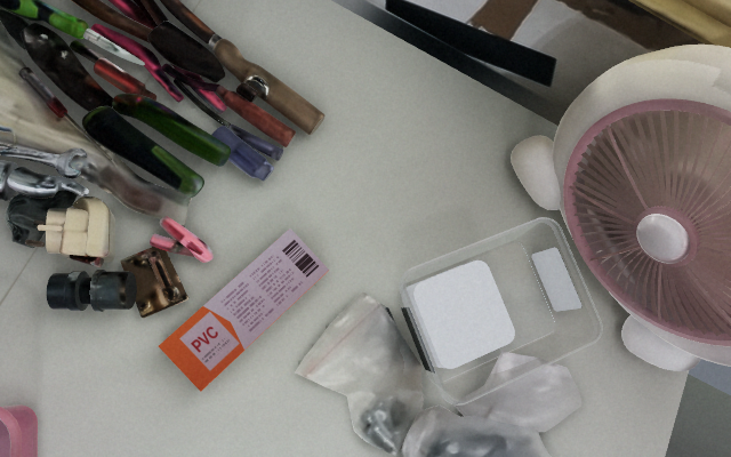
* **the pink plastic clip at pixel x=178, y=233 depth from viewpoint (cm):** 49
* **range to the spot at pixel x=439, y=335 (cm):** 50
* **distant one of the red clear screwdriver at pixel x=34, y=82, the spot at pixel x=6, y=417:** red clear screwdriver at pixel x=34, y=82
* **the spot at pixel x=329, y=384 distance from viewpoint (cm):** 51
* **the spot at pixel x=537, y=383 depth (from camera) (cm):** 51
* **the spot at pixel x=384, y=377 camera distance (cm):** 51
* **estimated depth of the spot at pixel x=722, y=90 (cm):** 39
